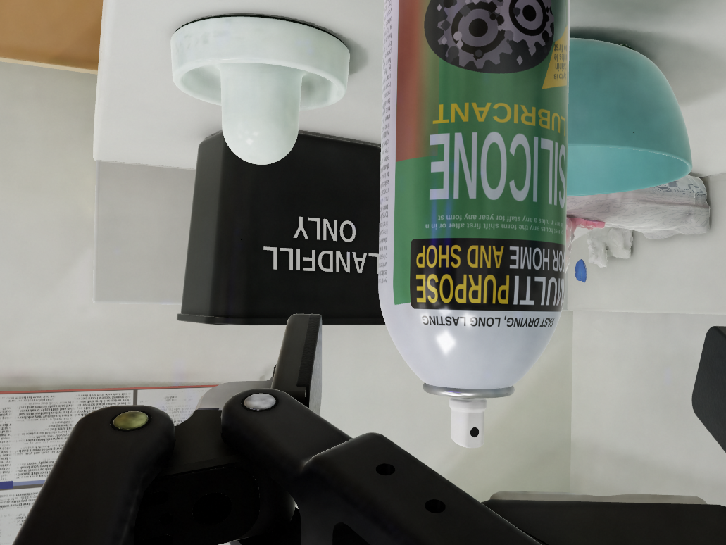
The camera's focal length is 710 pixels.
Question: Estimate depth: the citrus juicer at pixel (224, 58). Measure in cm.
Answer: Approx. 36.6 cm.

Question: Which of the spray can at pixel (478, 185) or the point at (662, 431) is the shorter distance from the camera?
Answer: The spray can at pixel (478, 185).

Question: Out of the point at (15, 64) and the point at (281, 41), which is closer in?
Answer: The point at (281, 41).

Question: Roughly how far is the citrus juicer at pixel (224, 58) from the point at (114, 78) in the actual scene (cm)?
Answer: Approx. 15.0 cm.

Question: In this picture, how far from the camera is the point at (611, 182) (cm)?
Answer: Approx. 48.1 cm.

